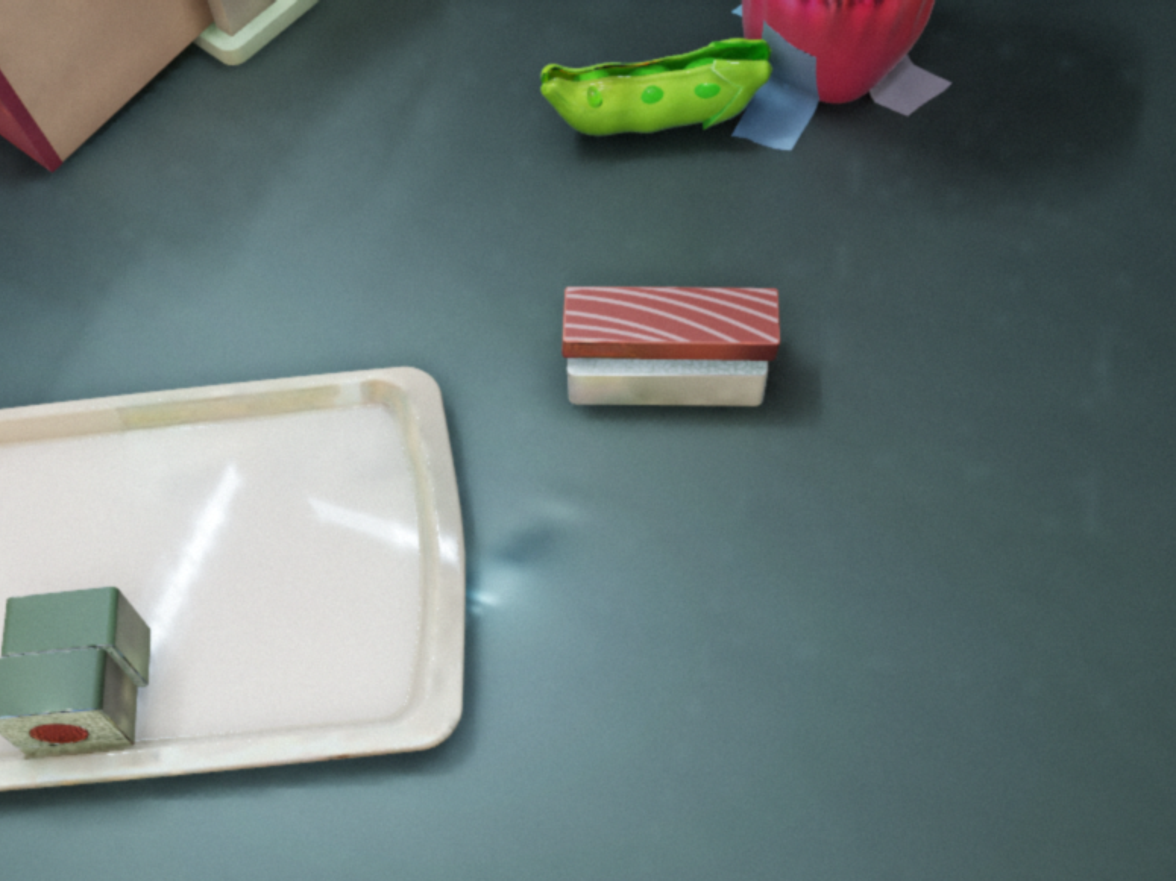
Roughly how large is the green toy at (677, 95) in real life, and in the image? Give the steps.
Real size: about 8.0 cm
Endpoints: (555, 110), (761, 86)
Apparent size = sqrt((761 - 555)^2 + (110 - 86)^2) = 207 px
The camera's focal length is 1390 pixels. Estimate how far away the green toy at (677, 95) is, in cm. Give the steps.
Depth = focal length * real size / apparent size = 1390 * 8.0 / 207 = 53.7 cm
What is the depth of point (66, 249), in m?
0.570
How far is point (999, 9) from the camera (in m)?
0.576
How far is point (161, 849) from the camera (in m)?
0.443
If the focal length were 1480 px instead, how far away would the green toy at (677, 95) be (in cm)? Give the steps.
Depth = focal length * real size / apparent size = 1480 * 8.0 / 207 = 57.2 cm
